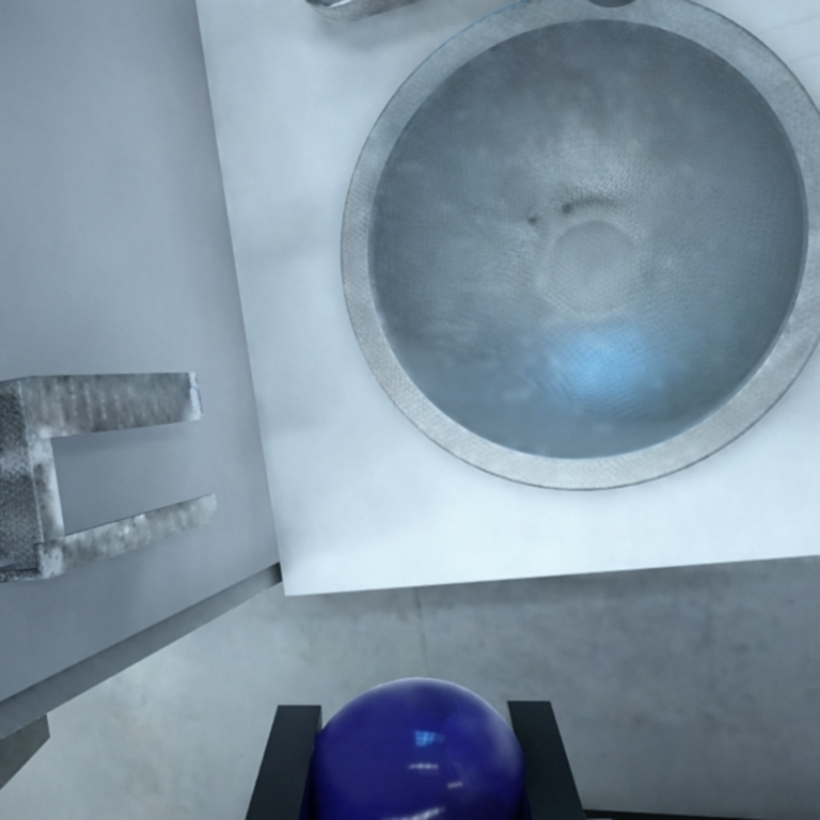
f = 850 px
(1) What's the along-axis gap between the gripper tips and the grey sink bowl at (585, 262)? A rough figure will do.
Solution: Estimated 9 inches.
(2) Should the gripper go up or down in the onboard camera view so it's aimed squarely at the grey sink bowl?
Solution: Up, in its own frame.
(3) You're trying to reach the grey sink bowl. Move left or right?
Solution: Right for the grey sink bowl.
